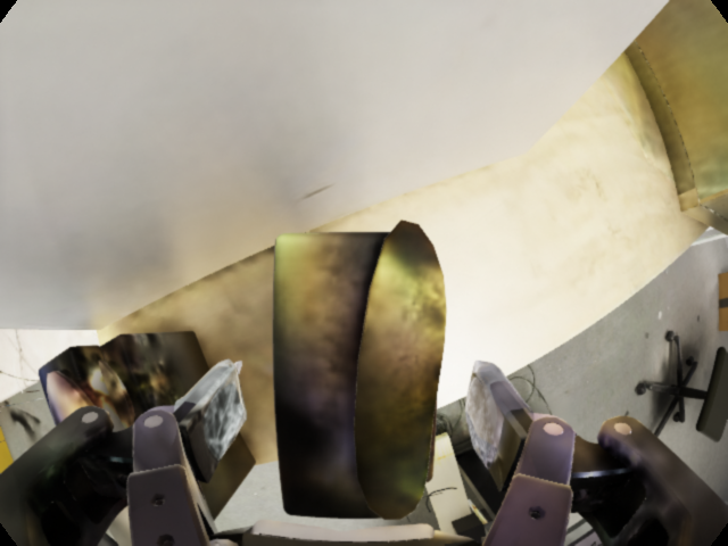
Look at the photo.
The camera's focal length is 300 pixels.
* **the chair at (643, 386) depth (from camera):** 1048mm
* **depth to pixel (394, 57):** 73mm
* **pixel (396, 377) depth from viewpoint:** 99mm
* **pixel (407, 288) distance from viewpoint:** 103mm
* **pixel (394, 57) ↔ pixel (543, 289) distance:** 240mm
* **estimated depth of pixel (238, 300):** 236mm
